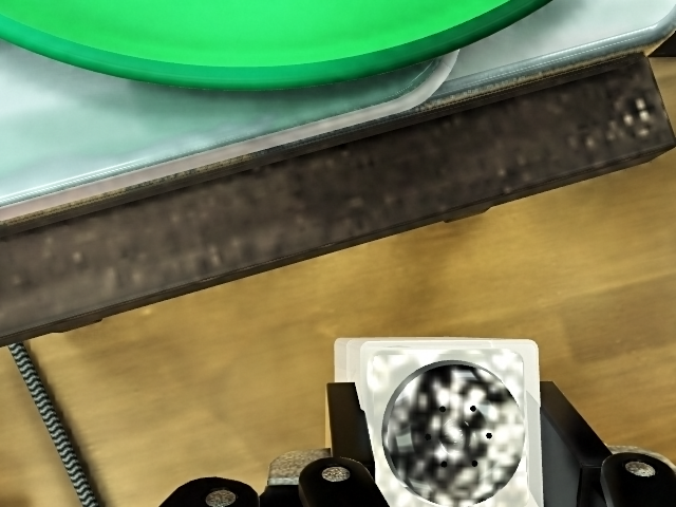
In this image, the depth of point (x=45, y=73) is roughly 12.8 cm.
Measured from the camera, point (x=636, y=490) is 11.5 cm away.
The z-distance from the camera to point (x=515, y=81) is 14.0 cm.
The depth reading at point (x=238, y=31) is 12.1 cm.
